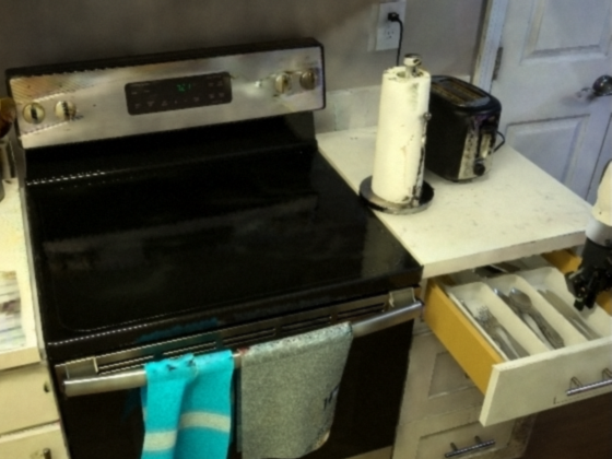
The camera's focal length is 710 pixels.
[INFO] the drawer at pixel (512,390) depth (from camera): 133 cm
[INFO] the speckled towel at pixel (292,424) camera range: 147 cm
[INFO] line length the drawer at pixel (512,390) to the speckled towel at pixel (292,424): 44 cm
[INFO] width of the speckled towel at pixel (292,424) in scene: 22 cm
